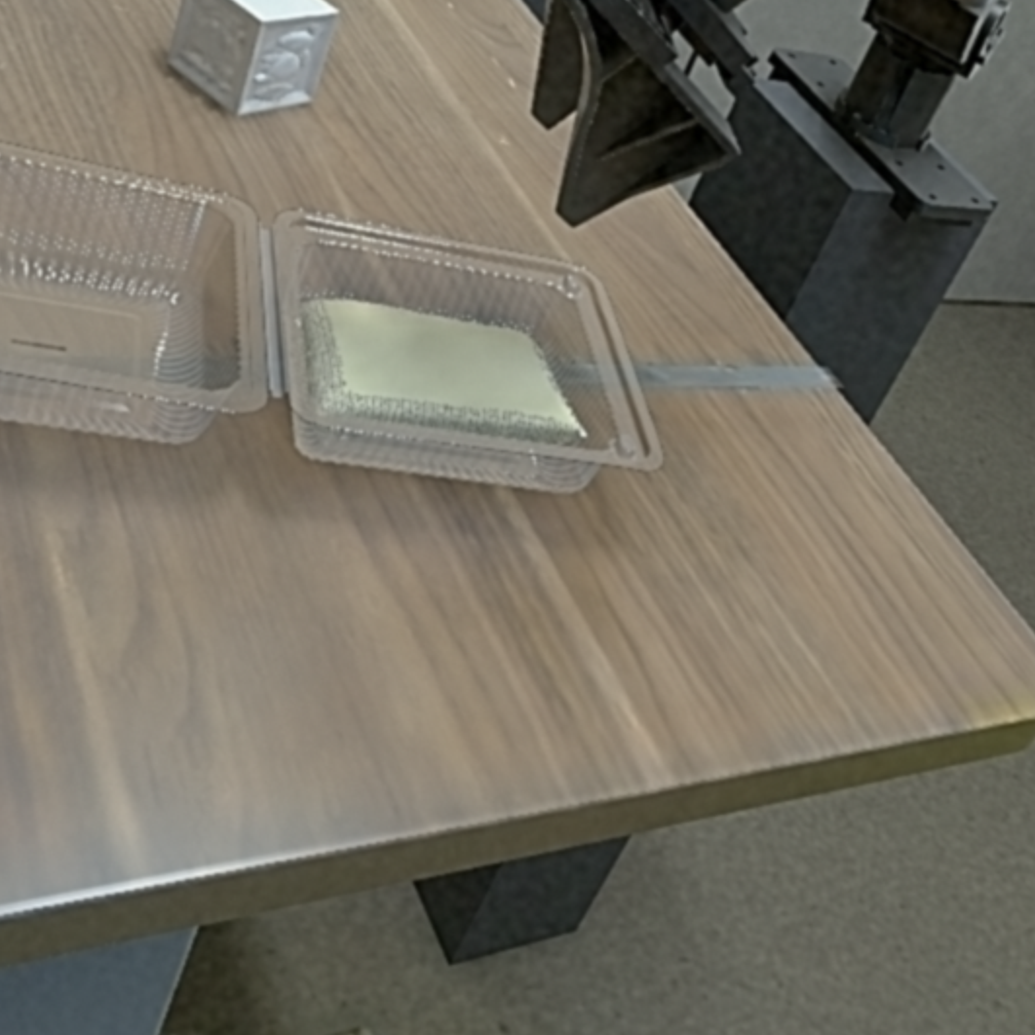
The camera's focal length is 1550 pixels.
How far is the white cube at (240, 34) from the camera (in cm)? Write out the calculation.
Real span ≈ 7.3 cm
Opposite edges: (177, 17), (325, 59)
Span in pixels = √((325 - 177)² + (59 - 17)²) = 154 px
Depth = focal length · real span / span in pixels = 1550 · 7.3 / 154 = 73.5 cm
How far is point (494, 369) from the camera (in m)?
0.635
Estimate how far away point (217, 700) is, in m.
0.476
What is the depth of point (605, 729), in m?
0.530
